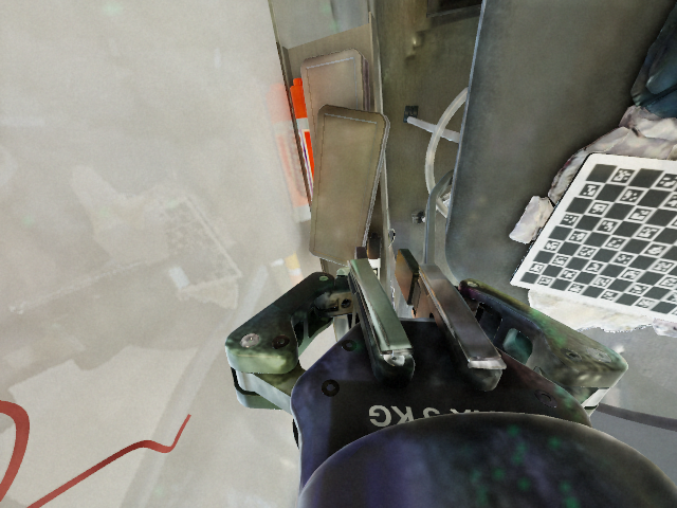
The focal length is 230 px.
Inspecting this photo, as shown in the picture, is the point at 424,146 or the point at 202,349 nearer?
the point at 202,349

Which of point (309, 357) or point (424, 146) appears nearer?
point (309, 357)

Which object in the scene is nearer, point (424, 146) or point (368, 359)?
point (368, 359)

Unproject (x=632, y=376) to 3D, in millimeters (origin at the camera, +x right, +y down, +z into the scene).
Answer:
(1500, 624, 1194)

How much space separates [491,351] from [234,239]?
138 mm

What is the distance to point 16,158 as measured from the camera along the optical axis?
6.5 centimetres

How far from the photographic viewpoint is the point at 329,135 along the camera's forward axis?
0.572 feet

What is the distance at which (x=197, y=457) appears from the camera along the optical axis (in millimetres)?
118

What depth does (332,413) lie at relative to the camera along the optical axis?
6.0 cm

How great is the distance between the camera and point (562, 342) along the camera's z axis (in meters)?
0.083

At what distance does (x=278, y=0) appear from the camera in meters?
0.197

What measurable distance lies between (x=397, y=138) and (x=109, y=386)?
3.643 ft

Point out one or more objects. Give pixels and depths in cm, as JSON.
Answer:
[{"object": "whiteboard eraser", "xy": [348, 134], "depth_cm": 17.0}]

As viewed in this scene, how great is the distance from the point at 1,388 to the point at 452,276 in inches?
52.59

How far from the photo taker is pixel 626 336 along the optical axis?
1112 millimetres

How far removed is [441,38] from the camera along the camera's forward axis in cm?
82.3

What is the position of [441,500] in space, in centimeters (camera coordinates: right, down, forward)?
(1.3, 3.1, 3.0)

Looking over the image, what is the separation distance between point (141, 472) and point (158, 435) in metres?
0.012
